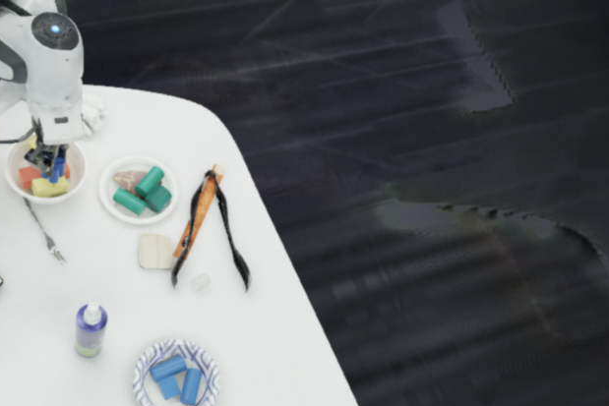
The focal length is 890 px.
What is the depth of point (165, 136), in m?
1.81
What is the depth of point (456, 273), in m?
2.72
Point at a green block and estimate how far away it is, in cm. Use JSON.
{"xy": [154, 202], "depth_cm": 169.4}
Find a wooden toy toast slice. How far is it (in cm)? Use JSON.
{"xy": [149, 253], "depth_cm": 168.1}
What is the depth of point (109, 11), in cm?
285.6
